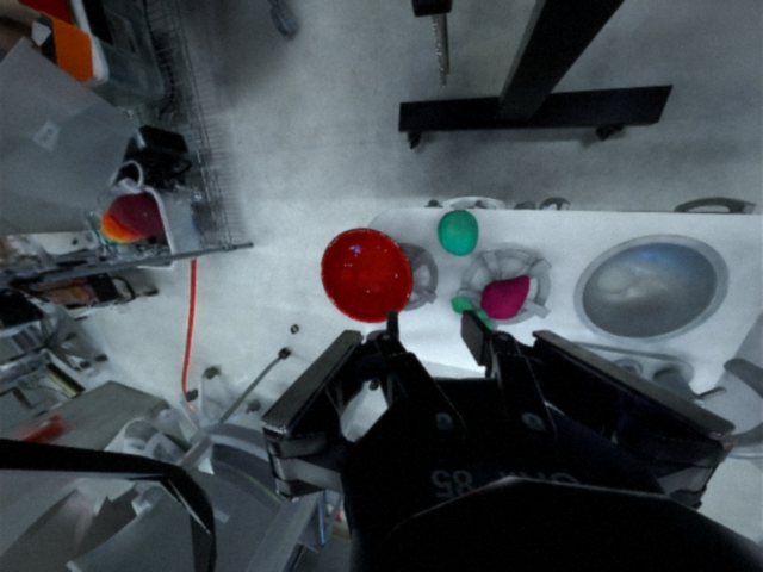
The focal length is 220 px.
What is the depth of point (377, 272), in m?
0.41
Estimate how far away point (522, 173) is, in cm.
67.0
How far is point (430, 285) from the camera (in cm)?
40.0
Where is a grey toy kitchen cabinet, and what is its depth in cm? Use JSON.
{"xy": [725, 201], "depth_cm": 37.6}
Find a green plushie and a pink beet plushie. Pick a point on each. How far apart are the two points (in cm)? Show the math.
Green plushie: at (465, 229), depth ≈ 31.7 cm
Pink beet plushie: at (501, 306), depth ≈ 32.2 cm
Gap across the image ≈ 12.2 cm
Depth gap = 32.2 − 31.7 = 0.5 cm
Distance = √(gap across the image² + depth gap²) = √(12.2² + 0.5²) = 12.2 cm
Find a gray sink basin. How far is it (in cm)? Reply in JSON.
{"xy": [684, 296], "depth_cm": 33.2}
